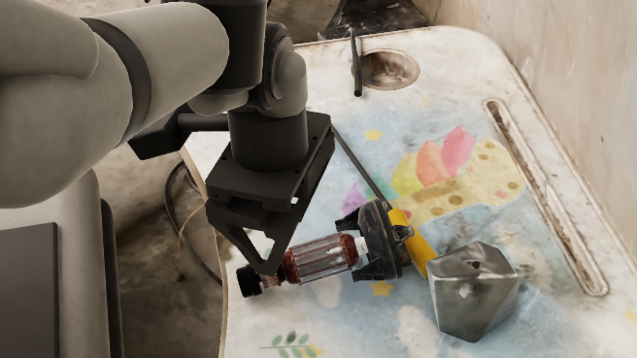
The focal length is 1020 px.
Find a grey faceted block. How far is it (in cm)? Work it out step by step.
Pixel: (482, 293)
Edge pixels: (456, 249), (490, 331)
Size in pixels = sqrt((490 - 456)^2 + (331 - 249)^2) = 89 px
Physical size: about 7.6 cm
Distance from the camera = focal length * physical size / size in pixels = 1020 * 7.6 / 89 = 87.1 cm
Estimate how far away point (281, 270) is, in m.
0.882
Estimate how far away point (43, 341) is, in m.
0.903
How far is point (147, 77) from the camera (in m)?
0.468
